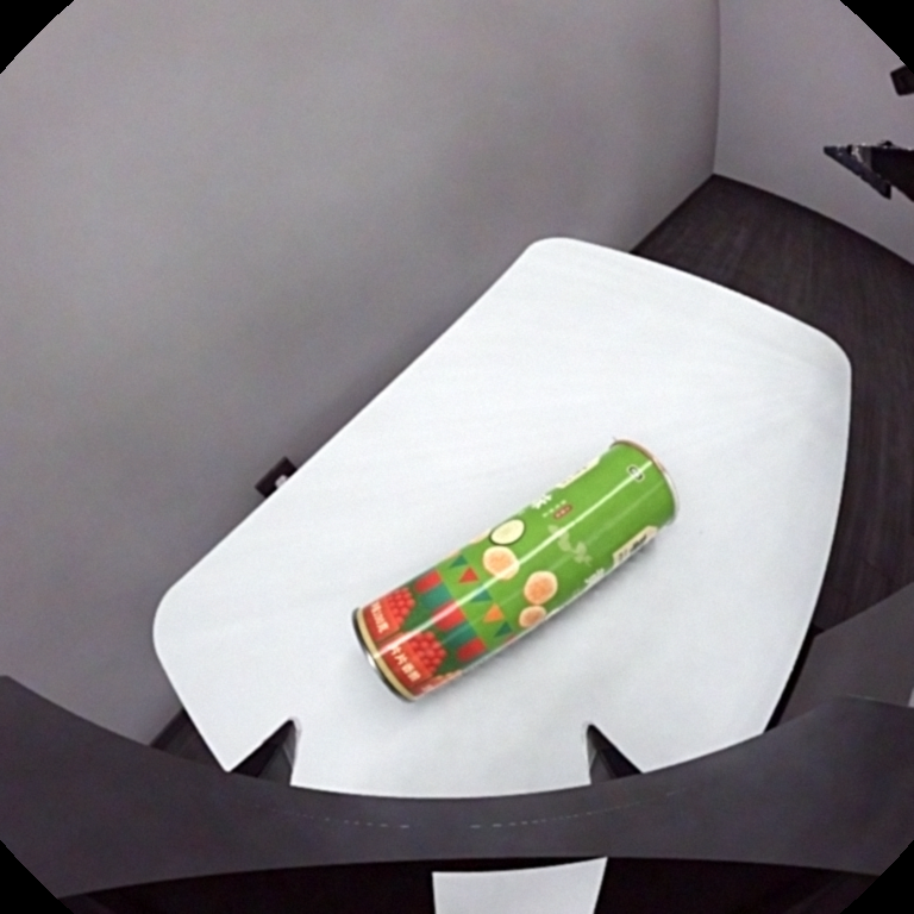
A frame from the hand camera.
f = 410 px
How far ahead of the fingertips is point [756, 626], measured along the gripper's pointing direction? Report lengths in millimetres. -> 102 millimetres.
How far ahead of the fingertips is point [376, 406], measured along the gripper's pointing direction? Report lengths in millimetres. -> 312 millimetres.
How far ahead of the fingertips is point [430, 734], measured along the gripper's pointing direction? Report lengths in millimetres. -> 96 millimetres.
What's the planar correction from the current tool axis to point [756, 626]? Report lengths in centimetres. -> Right: 21 centimetres and down: 5 centimetres.
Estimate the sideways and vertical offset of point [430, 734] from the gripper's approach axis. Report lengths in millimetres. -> Left: 12 millimetres and down: 116 millimetres.
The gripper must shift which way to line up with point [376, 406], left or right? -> Left.
